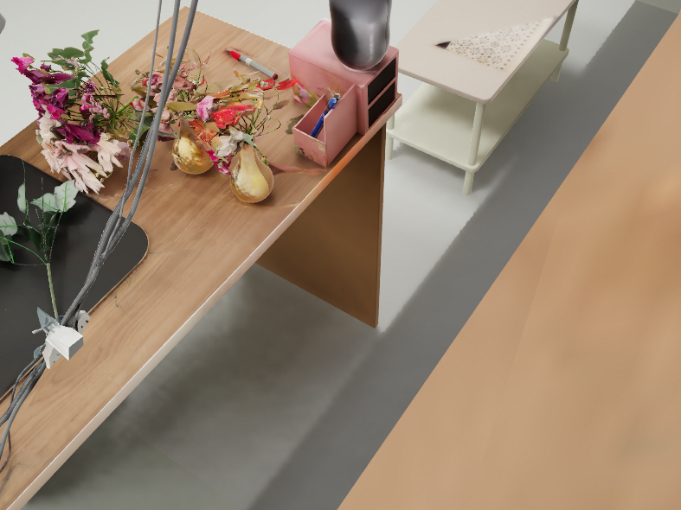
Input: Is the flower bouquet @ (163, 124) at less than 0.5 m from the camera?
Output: no
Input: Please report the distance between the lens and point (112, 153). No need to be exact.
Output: about 1.2 m
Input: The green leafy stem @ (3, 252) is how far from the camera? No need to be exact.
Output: about 1.2 m
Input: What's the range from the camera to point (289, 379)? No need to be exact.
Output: about 1.9 m
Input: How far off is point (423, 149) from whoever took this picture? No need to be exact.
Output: about 2.2 m
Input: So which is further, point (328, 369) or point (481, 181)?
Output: point (481, 181)
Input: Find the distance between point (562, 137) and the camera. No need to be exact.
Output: about 2.4 m
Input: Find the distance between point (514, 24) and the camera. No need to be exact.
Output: about 2.1 m
